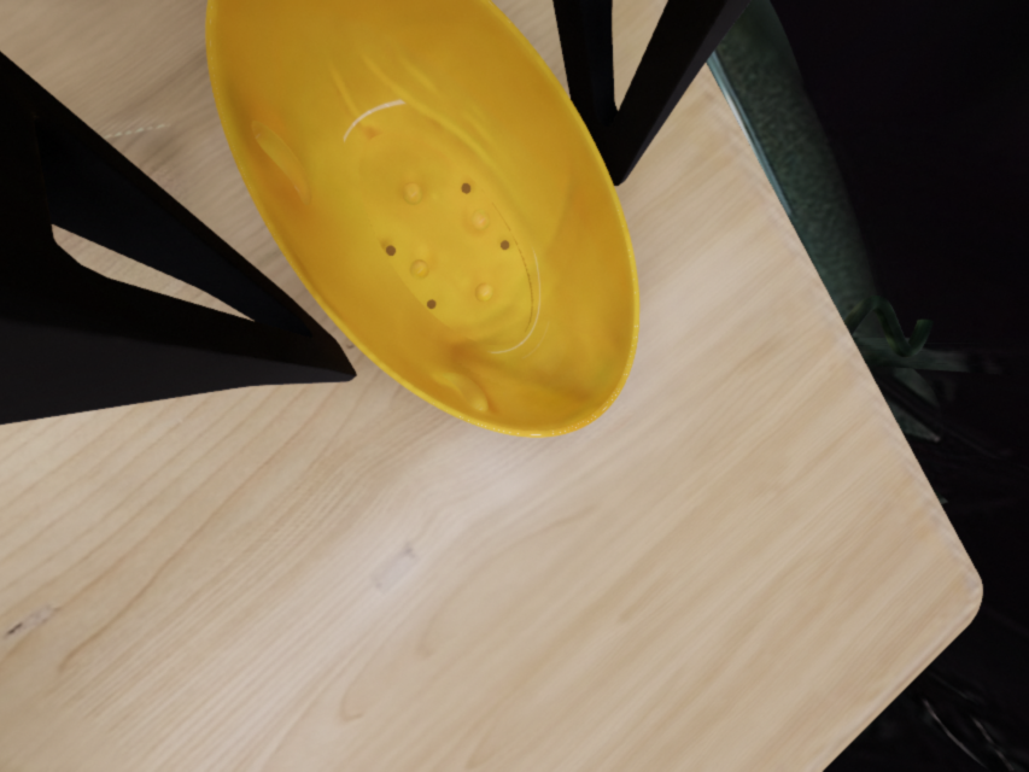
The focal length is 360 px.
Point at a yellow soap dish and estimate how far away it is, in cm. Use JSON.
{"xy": [443, 110], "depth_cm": 10.8}
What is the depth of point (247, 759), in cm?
15.1
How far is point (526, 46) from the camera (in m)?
0.083
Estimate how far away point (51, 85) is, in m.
0.112
